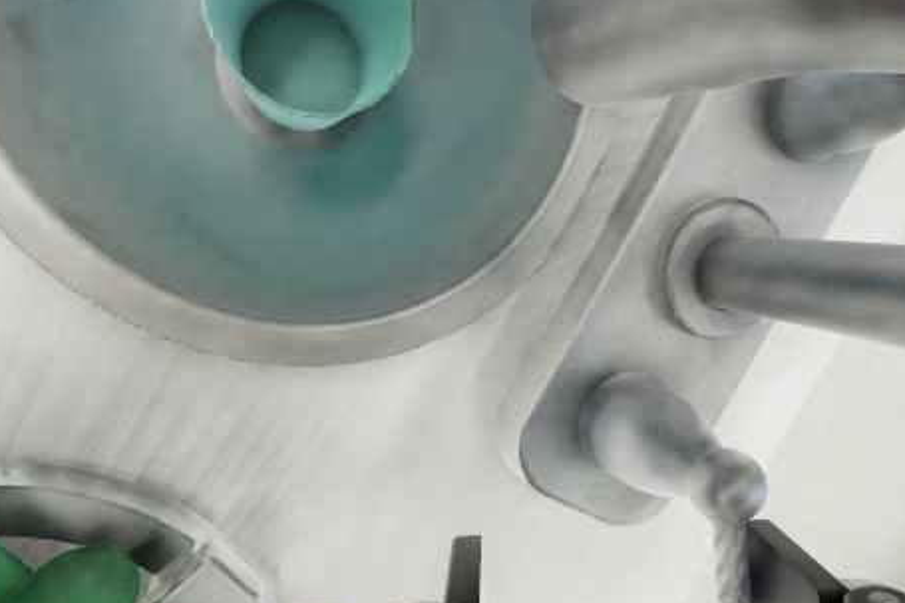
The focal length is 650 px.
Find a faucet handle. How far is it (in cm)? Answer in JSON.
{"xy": [677, 446], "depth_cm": 15.2}
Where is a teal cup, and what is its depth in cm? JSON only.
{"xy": [339, 10], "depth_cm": 20.0}
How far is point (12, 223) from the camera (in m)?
0.142
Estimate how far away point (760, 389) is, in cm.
21.6
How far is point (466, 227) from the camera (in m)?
0.197
